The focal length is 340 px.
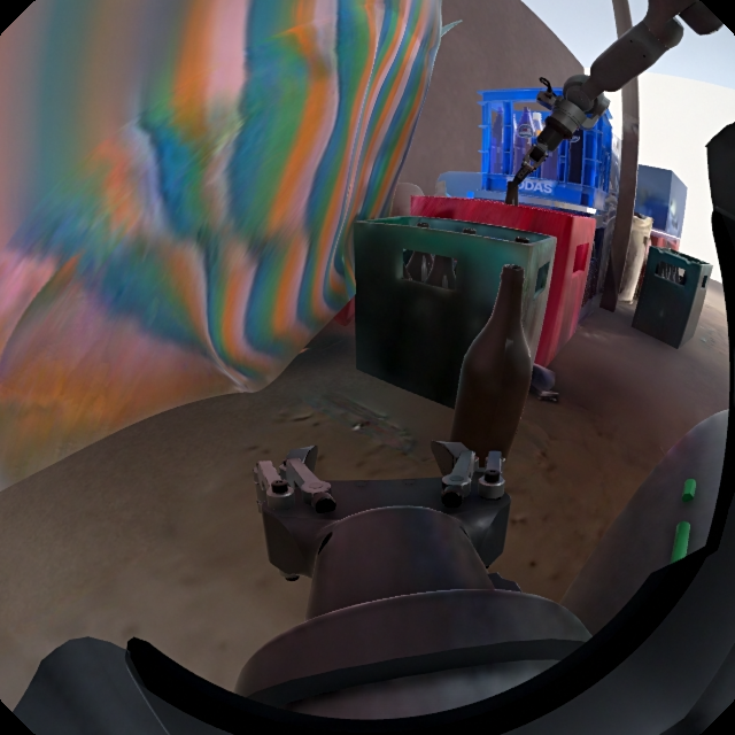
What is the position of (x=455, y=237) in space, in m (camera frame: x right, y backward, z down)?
(0.125, -0.451, -0.185)

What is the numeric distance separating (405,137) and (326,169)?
293 millimetres

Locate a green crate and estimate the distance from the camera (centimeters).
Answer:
[657,301], 82.8 centimeters

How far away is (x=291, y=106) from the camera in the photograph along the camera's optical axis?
0.23m

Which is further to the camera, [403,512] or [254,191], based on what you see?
[254,191]

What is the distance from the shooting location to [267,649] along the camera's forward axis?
37mm

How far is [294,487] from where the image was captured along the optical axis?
14.0 cm

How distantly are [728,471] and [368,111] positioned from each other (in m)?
0.52

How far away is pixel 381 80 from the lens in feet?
1.18

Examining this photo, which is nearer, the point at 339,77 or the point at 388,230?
the point at 339,77

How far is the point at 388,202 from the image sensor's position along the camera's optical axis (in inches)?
24.08

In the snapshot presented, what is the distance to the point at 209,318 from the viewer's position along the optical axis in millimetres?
293

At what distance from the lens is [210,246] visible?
0.26m

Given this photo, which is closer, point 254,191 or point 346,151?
point 254,191

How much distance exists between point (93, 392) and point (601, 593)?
0.35 meters

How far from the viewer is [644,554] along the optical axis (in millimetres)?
118

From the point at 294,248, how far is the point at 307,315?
11.0 centimetres

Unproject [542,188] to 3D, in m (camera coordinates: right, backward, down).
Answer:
(0.526, -0.835, -0.536)
